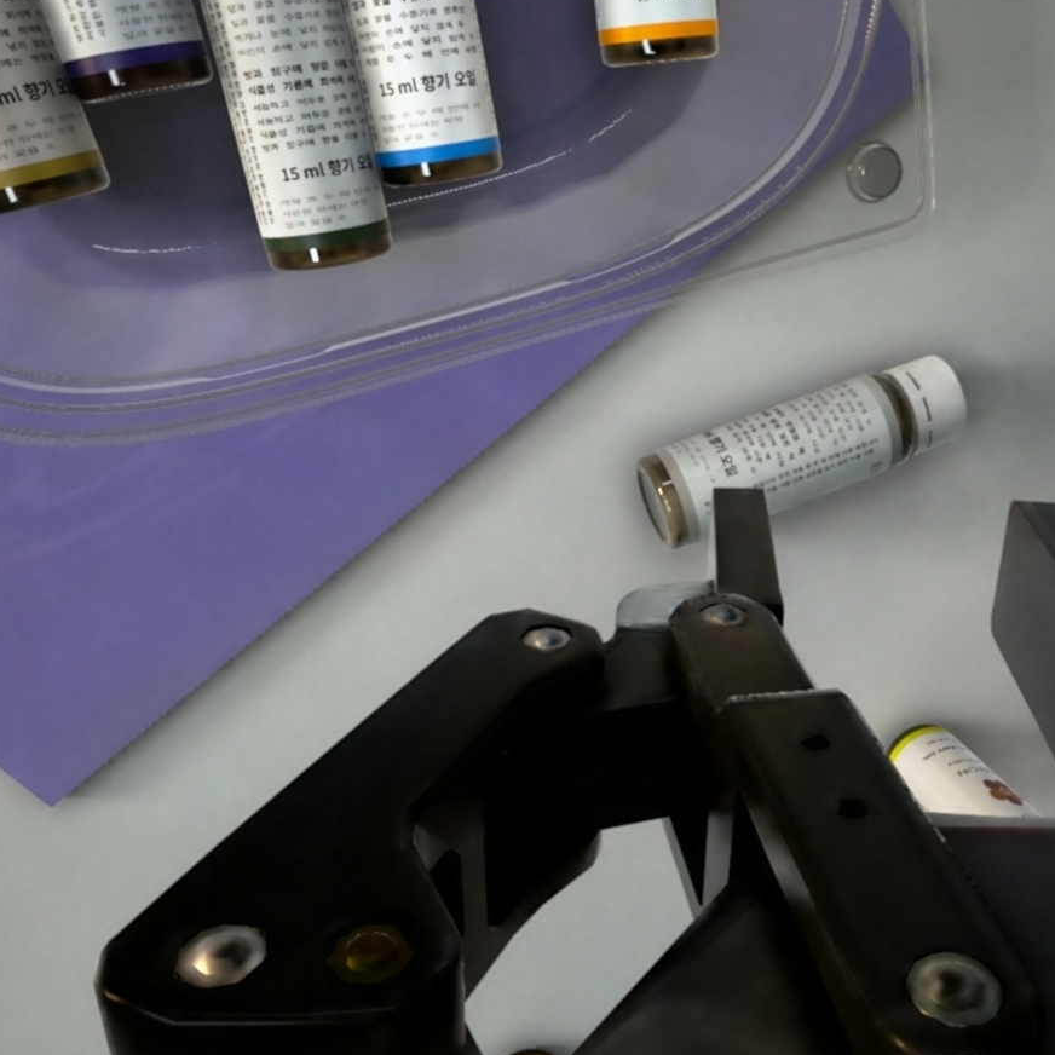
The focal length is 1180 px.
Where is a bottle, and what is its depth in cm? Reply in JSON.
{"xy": [322, 168], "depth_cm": 21.3}
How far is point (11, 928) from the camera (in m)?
0.271
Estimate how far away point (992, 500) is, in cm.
32.0
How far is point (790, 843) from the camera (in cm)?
8.6
